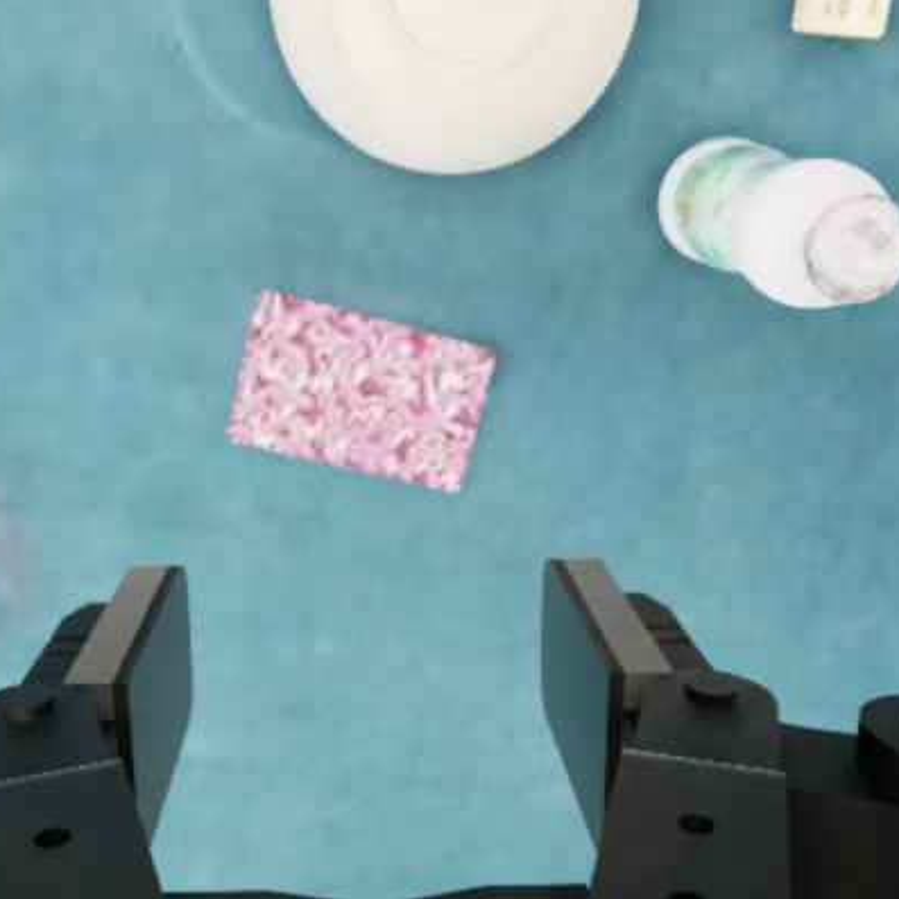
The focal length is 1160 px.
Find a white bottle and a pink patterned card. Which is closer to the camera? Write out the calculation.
White bottle: at (734, 186), depth ≈ 32.8 cm
Pink patterned card: at (340, 356), depth ≈ 39.8 cm
Depths: 32.8 < 39.8
Answer: white bottle
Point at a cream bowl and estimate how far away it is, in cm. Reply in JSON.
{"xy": [415, 91], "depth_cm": 32.4}
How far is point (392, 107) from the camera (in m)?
0.330
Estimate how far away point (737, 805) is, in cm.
8.2
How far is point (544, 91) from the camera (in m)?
0.327
